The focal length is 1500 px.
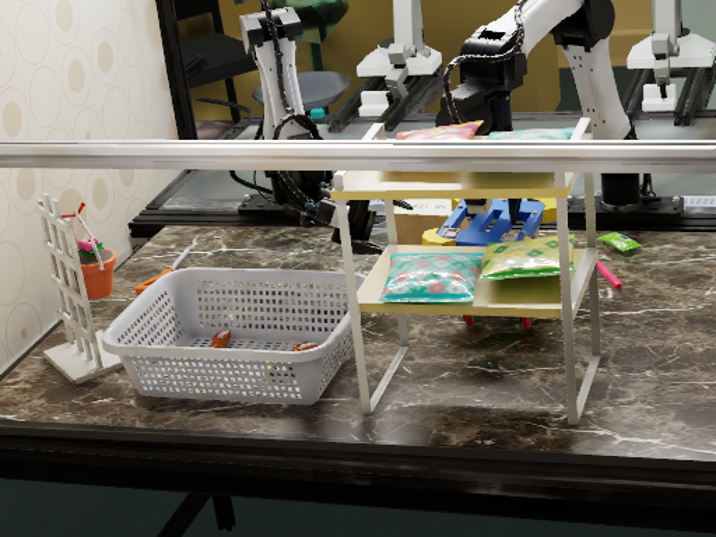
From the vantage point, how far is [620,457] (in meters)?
1.896

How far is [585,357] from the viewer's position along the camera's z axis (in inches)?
84.24

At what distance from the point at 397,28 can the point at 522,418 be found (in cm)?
144.7

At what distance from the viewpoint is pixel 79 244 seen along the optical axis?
227.4 centimetres

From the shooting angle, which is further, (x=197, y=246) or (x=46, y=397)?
(x=197, y=246)

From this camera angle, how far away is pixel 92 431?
2.133 meters

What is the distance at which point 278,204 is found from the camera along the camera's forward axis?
273.3 centimetres

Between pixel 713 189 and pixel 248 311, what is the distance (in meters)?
0.853

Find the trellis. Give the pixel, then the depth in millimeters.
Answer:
(83, 357), 2321 millimeters

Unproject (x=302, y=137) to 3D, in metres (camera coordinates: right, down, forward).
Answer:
(-0.087, -0.206, 2.369)

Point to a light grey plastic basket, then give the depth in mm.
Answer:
(313,362), 2054 mm

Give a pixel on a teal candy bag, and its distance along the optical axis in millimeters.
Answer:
[414,274], 2010 millimeters

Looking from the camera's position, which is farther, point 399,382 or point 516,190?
point 399,382

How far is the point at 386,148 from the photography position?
1.779 meters

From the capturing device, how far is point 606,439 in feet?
6.341

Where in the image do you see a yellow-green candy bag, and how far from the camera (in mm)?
(501, 260), 2000 mm

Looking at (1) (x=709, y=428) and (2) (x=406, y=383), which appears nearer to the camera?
(1) (x=709, y=428)

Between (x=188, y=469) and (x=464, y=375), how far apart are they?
1.348 ft

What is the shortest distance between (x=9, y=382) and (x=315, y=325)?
0.478 metres

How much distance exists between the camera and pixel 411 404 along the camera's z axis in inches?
81.83

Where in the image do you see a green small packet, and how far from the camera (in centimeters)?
[611,238], 246.9 centimeters

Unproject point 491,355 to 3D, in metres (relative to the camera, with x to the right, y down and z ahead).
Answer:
(0.194, 0.127, 2.179)
